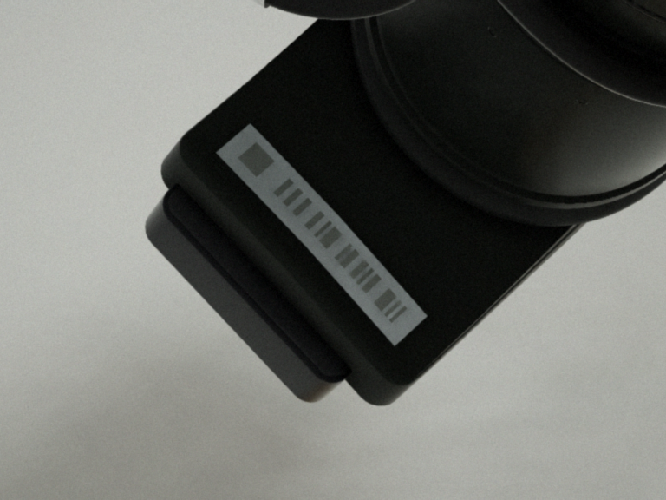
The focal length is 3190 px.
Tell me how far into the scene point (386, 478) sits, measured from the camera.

617 mm.

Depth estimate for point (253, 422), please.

628 mm.

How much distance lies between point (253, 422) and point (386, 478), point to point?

30 mm.

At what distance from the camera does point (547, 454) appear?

617 mm.

